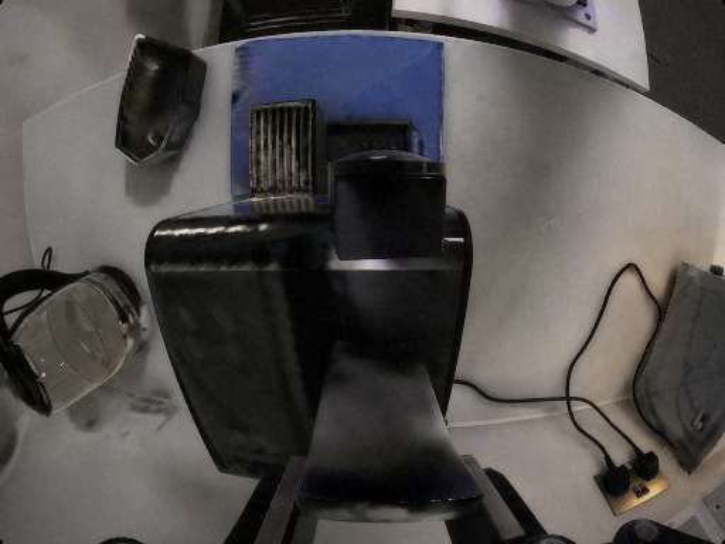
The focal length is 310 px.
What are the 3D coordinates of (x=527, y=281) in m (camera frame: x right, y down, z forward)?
(0.227, 0.013, 0.386)

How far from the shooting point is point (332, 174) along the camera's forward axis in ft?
0.458

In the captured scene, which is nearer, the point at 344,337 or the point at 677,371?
the point at 344,337

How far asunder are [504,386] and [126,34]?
4.114ft

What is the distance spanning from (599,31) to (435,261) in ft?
2.350

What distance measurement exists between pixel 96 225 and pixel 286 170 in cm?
37.8

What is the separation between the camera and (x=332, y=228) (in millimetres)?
134

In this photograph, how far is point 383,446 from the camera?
0.226ft

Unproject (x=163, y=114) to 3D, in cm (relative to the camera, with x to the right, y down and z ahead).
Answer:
(-24.3, -19.3, 29.1)

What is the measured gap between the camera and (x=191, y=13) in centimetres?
77.7

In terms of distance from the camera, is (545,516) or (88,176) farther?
(88,176)

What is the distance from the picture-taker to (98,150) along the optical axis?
33.4 cm

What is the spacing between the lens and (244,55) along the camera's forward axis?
0.975 feet

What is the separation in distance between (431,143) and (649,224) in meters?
0.398

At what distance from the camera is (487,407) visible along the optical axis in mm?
457

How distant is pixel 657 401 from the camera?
0.359 meters

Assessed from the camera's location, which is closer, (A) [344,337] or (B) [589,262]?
(A) [344,337]
